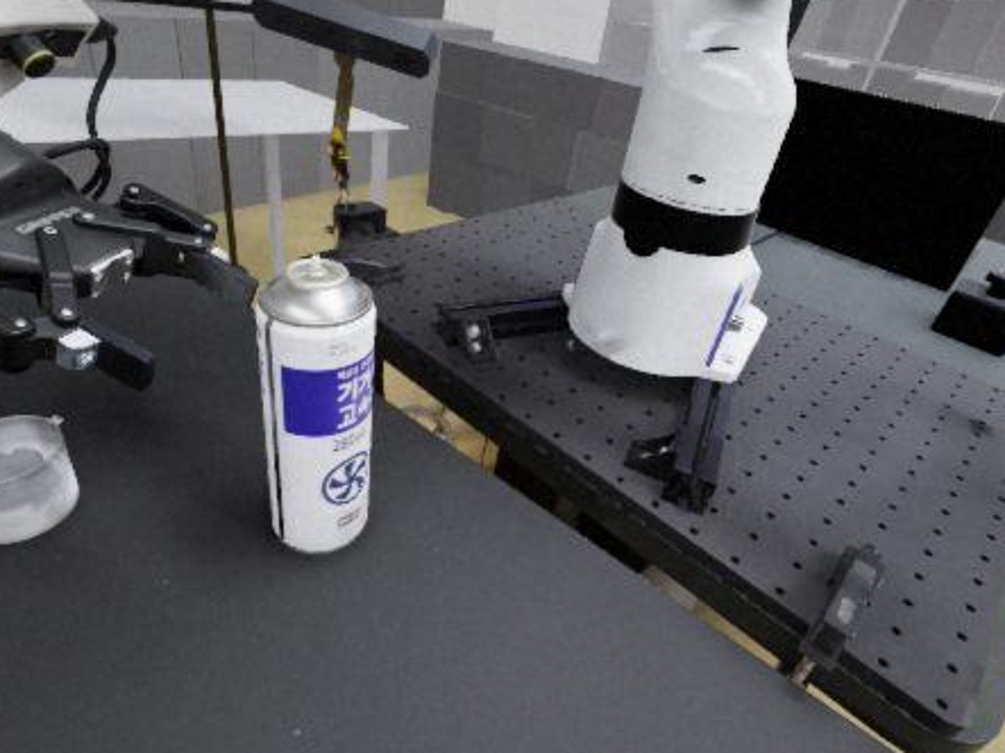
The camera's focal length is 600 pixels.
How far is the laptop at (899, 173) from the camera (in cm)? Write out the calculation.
Physical size: about 23.9 cm
Edges: (875, 265), (918, 104)
Apparent size = sqrt((918 - 875)^2 + (265 - 104)^2) = 167 px
Depth = focal length * physical size / apparent size = 600 * 23.9 / 167 = 85.9 cm
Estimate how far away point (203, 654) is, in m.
0.315
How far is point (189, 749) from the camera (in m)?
0.278
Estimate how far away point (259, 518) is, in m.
0.394
